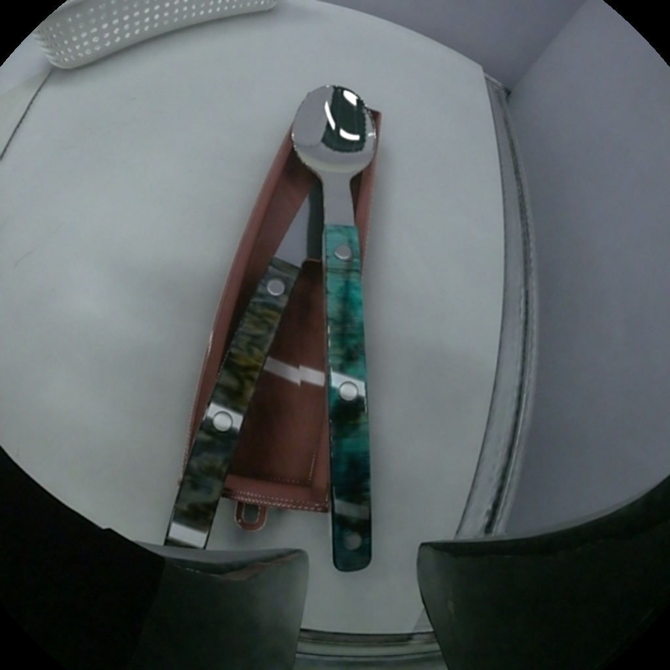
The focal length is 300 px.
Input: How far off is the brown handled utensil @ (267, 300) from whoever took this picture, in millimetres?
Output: 94 mm
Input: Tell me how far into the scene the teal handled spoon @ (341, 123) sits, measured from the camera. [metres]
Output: 0.129 m
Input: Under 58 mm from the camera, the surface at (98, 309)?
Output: no
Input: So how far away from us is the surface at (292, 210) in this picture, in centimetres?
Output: 13.1 cm
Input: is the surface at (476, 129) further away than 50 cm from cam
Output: no
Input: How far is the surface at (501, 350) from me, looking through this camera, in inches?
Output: 6.3 in
